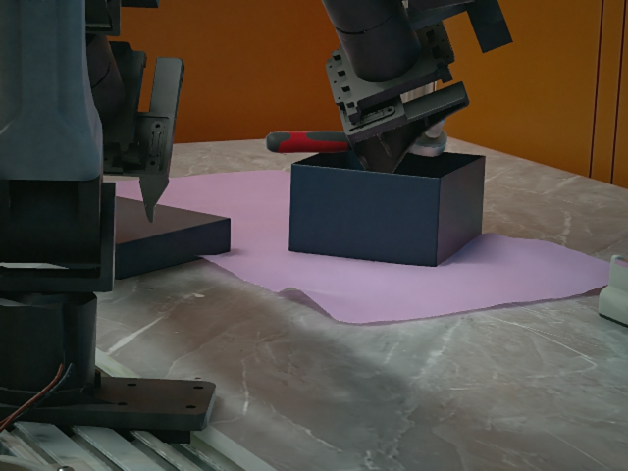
distance between the pink purple wrapping paper near [358, 291] and the dark blue box near [388, 221]: 4 inches
farther one between the dark blue box near [388, 221] and the point at [57, 314]: the dark blue box near [388, 221]
the point at [62, 375] vs the pink purple wrapping paper near [358, 291] closest: the point at [62, 375]
